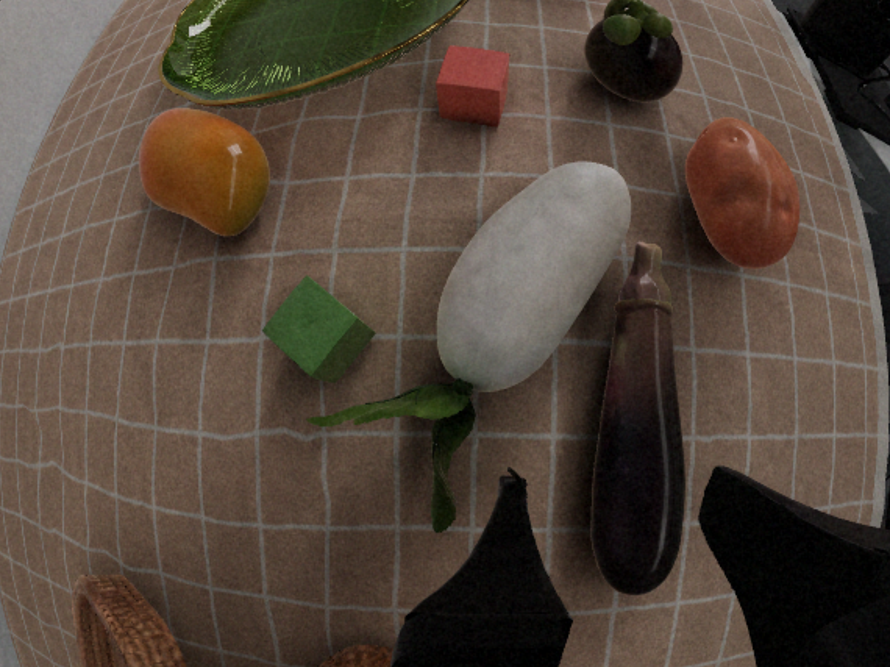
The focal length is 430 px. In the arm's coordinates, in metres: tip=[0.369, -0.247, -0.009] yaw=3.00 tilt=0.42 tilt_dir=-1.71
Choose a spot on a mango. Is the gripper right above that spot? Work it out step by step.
Mango: pixel (186, 144)
Going straight down, the gripper lands at: (561, 465)
Gap right in the image ≈ -0.198 m
Gap up in the image ≈ 0.163 m
Image right, in the arm's axes = (cos(yaw), sin(yaw)) = (cos(3.00), sin(3.00)) = (-0.990, 0.141)
Image up, in the arm's axes = (-sin(yaw), cos(yaw)) = (-0.141, -0.990)
Move = gap right * image right + gap up * image up = -0.198 * (-0.990, 0.141) + 0.163 * (-0.141, -0.990) = (0.173, -0.189) m
New position = tip + move = (0.369, -0.247) + (0.173, -0.189) = (0.542, -0.436) m
Distance to move = sqrt(0.173^2 + (-0.189)^2) = 0.256 m
Lined up (within 0.02 m)? 0.256 >= 0.02, so no
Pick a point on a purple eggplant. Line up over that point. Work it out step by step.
Purple eggplant: pixel (647, 558)
Going straight down, the gripper lands at: (561, 465)
Gap right in the image ≈ 0.032 m
Gap up in the image ≈ -0.038 m
Image right, in the arm's axes = (cos(yaw), sin(yaw)) = (cos(3.00), sin(3.00)) = (-0.990, 0.141)
Image up, in the arm's axes = (-sin(yaw), cos(yaw)) = (-0.141, -0.990)
Move = gap right * image right + gap up * image up = 0.032 * (-0.990, 0.141) + (-0.038) * (-0.141, -0.990) = (-0.026, 0.042) m
New position = tip + move = (0.369, -0.247) + (-0.026, 0.042) = (0.343, -0.205) m
Distance to move = sqrt((-0.026)^2 + 0.042^2) = 0.049 m
Lined up before the move (within 0.02 m)? 0.049 >= 0.02, so no
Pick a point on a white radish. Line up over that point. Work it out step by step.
White radish: pixel (495, 324)
Going straight down, the gripper lands at: (561, 465)
Gap right in the image ≈ -0.035 m
Gap up in the image ≈ 0.058 m
Image right, in the arm's axes = (cos(yaw), sin(yaw)) = (cos(3.00), sin(3.00)) = (-0.990, 0.141)
Image up, in the arm's axes = (-sin(yaw), cos(yaw)) = (-0.141, -0.990)
Move = gap right * image right + gap up * image up = -0.035 * (-0.990, 0.141) + 0.058 * (-0.141, -0.990) = (0.026, -0.062) m
New position = tip + move = (0.369, -0.247) + (0.026, -0.062) = (0.395, -0.309) m
Distance to move = sqrt(0.026^2 + (-0.062)^2) = 0.067 m
Lined up before the move (within 0.02 m)? 0.067 >= 0.02, so no
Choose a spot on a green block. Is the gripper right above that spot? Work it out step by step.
Green block: pixel (313, 339)
Going straight down, the gripper lands at: (561, 465)
Gap right in the image ≈ -0.114 m
Gap up in the image ≈ 0.055 m
Image right, in the arm's axes = (cos(yaw), sin(yaw)) = (cos(3.00), sin(3.00)) = (-0.990, 0.141)
Image up, in the arm's axes = (-sin(yaw), cos(yaw)) = (-0.141, -0.990)
Move = gap right * image right + gap up * image up = -0.114 * (-0.990, 0.141) + 0.055 * (-0.141, -0.990) = (0.105, -0.071) m
New position = tip + move = (0.369, -0.247) + (0.105, -0.071) = (0.474, -0.318) m
Distance to move = sqrt(0.105^2 + (-0.071)^2) = 0.127 m
Lined up (within 0.02 m)? 0.127 >= 0.02, so no
